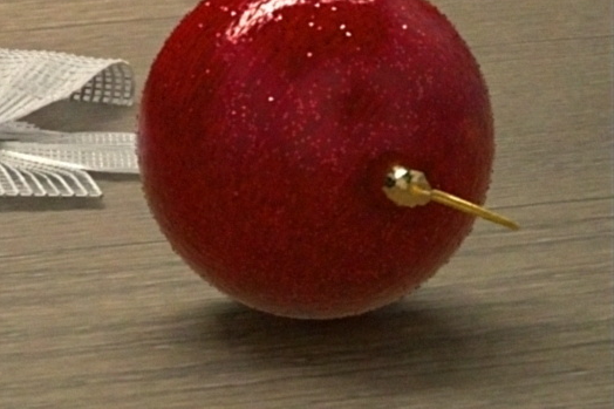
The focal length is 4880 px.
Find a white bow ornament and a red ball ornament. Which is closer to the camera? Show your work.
White bow ornament: at (16, 164), depth ≈ 68.3 cm
Red ball ornament: at (361, 111), depth ≈ 57.9 cm
Comparison: 57.9 < 68.3
Closer to the camera: red ball ornament
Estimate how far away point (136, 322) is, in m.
0.602
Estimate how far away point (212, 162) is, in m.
0.583
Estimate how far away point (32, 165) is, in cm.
68.1
